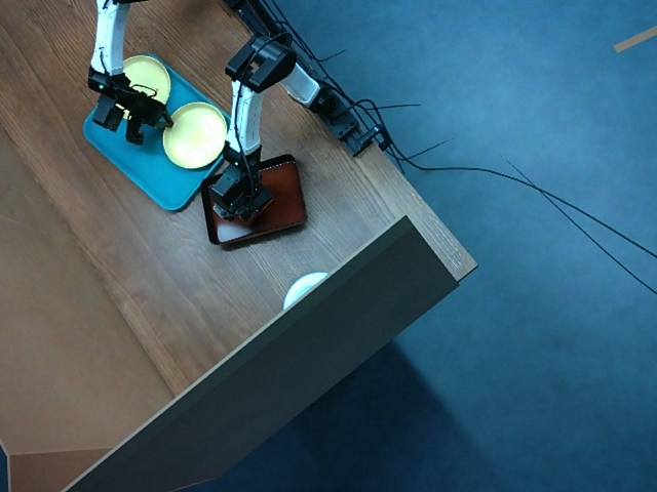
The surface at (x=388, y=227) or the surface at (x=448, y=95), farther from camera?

surface at (x=448, y=95)

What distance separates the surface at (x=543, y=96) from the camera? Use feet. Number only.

8.6

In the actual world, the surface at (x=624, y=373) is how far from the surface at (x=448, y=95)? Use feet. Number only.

3.6

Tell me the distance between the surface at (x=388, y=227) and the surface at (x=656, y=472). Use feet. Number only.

5.4

